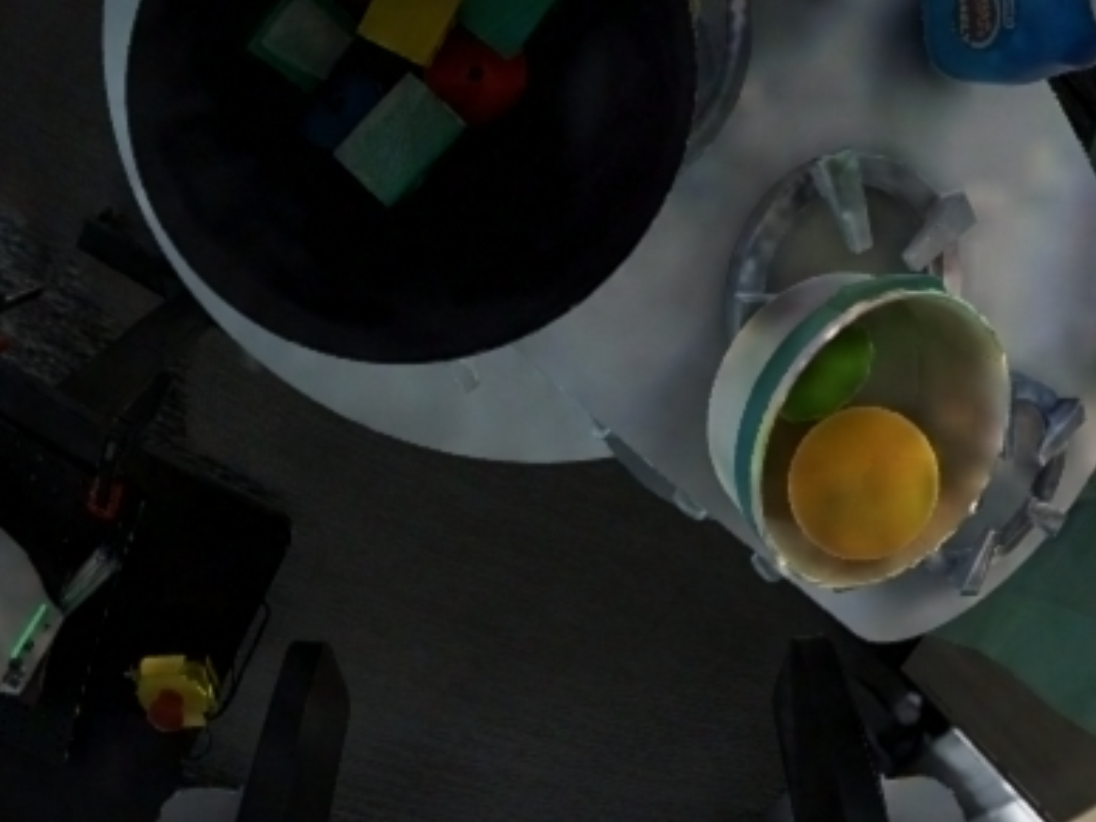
- What would you say the width of the green block at (413, 148) is, in mm? Leave out the unit.
= 36
- How much is the distance from the green block at (413, 148) to the black bowl at (300, 210), in mm? Leave out the unit.
= 54
- Report the depth value at the black bowl at (300, 210). (Unit: mm) Leave out the unit.
= 249
